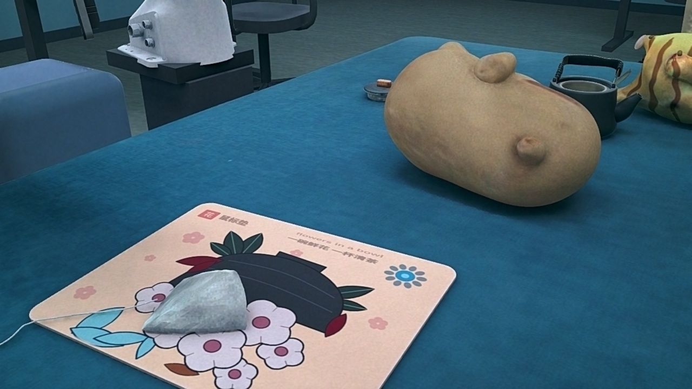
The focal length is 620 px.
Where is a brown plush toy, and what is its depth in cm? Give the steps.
Location: (532, 141)
Opposite edges: (393, 81), (597, 165)
Size in the image = √((597 - 393)² + (165 - 81)²) = 221 px
Physical size ≈ 21.0 cm
Distance = focal length · physical size / size in the image = 620 · 21.0 / 221 = 58.9 cm
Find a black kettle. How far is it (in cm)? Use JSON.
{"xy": [600, 106], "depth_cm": 74.8}
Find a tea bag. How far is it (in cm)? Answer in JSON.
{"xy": [205, 308], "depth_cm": 43.3}
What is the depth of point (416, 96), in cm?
60.0
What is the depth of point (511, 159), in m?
0.56
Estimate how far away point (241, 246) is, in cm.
53.8
